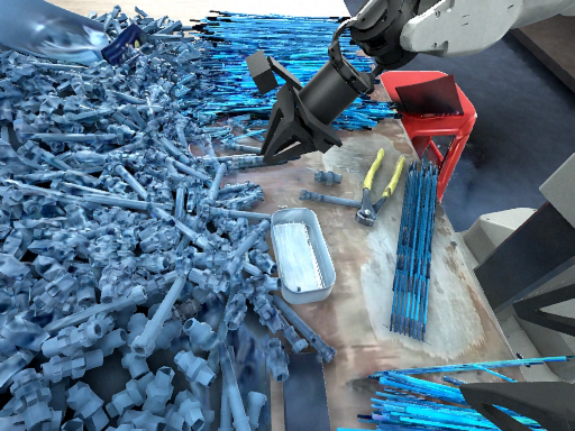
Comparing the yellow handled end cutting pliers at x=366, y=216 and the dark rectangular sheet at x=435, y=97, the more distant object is the dark rectangular sheet.
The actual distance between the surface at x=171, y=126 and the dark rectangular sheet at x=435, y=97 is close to 101.8 centimetres.
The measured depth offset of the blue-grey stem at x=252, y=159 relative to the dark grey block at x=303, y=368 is 12.3 centimetres.
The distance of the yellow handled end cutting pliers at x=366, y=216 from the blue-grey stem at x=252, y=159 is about 18.2 centimetres.
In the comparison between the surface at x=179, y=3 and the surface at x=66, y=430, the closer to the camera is the surface at x=66, y=430.
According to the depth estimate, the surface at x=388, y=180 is 53.9 centimetres from the camera.
